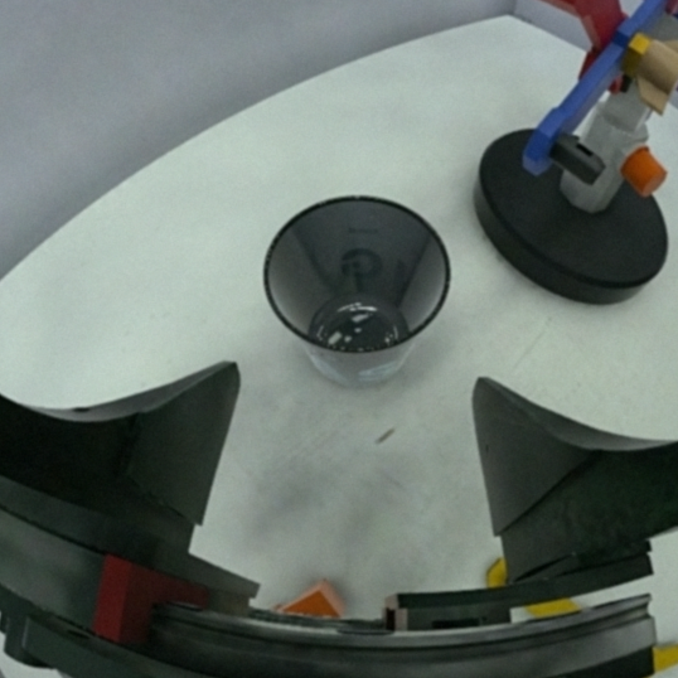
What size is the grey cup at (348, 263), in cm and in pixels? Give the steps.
Real size ≈ 8.9 cm
Edges: (305, 209), (413, 345)
Apparent size = sqrt((413 - 305)^2 + (345 - 209)^2) = 174 px
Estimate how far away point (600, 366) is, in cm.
25.7
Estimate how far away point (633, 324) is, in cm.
27.5
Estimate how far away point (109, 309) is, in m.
0.273
